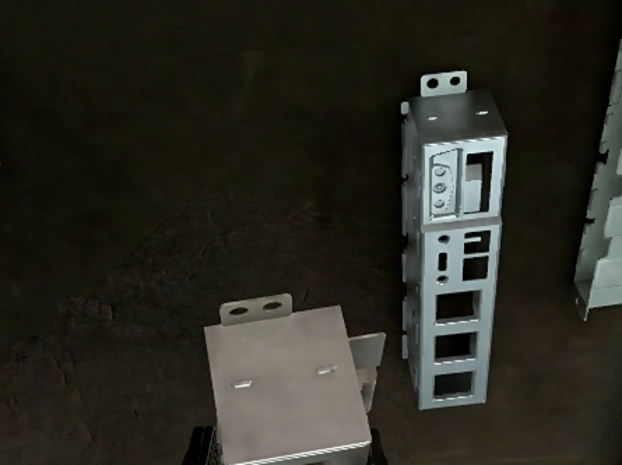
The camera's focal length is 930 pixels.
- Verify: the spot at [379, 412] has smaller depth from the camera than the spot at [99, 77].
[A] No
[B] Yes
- A
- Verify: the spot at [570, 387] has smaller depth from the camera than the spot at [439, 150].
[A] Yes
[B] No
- B
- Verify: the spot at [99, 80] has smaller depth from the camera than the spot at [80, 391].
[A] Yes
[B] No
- A
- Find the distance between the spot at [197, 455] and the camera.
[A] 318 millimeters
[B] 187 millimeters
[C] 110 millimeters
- B
